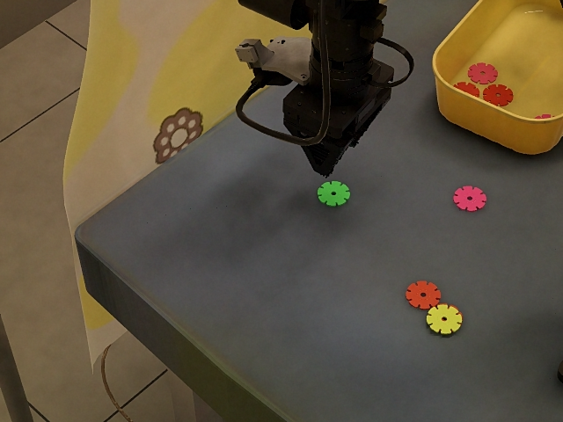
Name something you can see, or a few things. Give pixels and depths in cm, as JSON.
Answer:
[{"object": "red snowflake block", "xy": [416, 296], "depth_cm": 127.0}, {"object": "green snowflake block", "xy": [332, 188], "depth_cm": 136.2}, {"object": "pink snowflake block", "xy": [469, 191], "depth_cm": 135.6}, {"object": "yellow snowflake block", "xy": [437, 313], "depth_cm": 125.3}]

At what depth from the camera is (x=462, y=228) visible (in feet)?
4.356

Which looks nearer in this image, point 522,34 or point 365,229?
point 365,229

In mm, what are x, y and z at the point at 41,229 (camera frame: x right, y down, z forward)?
(-422, 32, 2317)

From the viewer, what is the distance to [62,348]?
2151mm

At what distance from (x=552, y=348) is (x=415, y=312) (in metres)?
0.133

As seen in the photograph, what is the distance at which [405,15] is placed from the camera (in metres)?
1.538

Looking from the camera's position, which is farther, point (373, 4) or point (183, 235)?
point (183, 235)

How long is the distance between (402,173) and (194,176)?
0.713 ft

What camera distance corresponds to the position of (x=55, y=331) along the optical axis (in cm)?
217.2

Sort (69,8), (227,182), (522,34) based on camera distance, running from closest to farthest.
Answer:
(227,182) < (522,34) < (69,8)

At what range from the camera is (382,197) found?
53.40 inches

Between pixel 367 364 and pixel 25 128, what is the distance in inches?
55.33

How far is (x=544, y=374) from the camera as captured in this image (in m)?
1.213

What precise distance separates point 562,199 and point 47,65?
1472mm

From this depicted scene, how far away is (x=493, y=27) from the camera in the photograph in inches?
58.93

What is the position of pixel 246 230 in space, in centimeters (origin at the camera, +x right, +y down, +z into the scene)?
(-3.5, 2.0, 133.1)

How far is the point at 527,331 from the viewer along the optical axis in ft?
4.083
